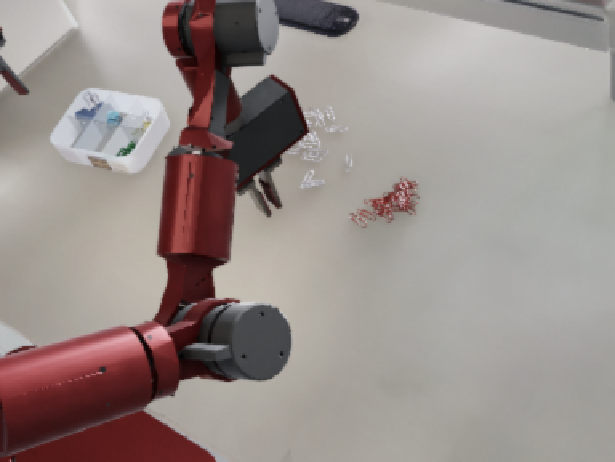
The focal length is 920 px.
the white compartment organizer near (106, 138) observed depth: 1.319 metres
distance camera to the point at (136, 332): 0.758 metres
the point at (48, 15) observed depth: 1.444 metres
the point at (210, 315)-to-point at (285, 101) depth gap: 0.245 metres
